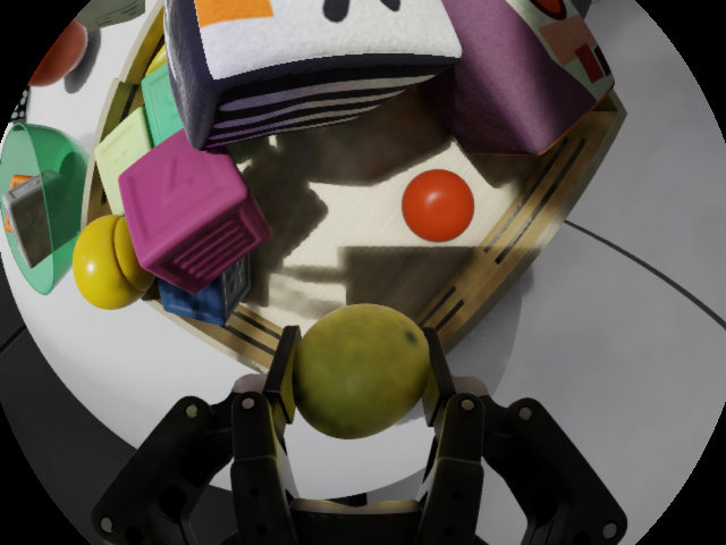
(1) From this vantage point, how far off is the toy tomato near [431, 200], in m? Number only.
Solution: 0.135
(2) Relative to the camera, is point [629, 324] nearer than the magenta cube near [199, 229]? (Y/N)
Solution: N.
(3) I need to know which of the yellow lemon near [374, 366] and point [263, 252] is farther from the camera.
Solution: point [263, 252]
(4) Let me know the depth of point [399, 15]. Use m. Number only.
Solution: 0.044
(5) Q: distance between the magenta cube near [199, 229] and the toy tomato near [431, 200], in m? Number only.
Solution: 0.112
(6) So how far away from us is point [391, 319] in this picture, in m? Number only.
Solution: 0.090
